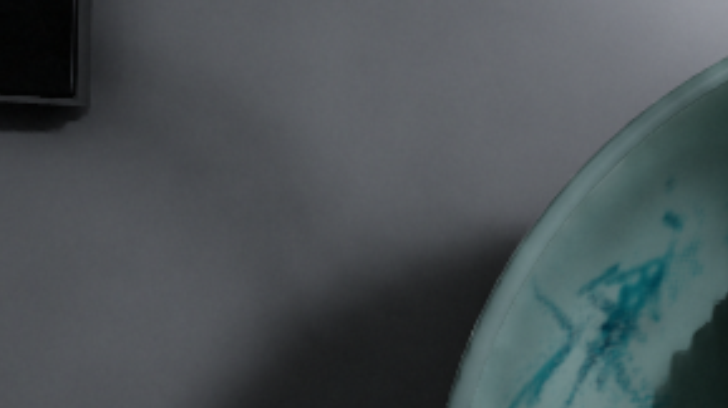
The camera sees pixel column 54, row 300 at a depth of 0.22 m.
The picture puts pixel column 159, row 18 at a depth of 0.23 m.
Measured point to point, pixel column 159, row 18 and pixel column 295, row 190 are 0.04 m apart.
distance from pixel column 167, row 288 to pixel column 185, row 336 is roughly 0.01 m
From the lens, pixel column 69, row 13 is about 0.21 m away.
Pixel column 51, row 222 is at a depth of 0.22 m.
The depth of pixel column 167, row 288 is 0.22 m.
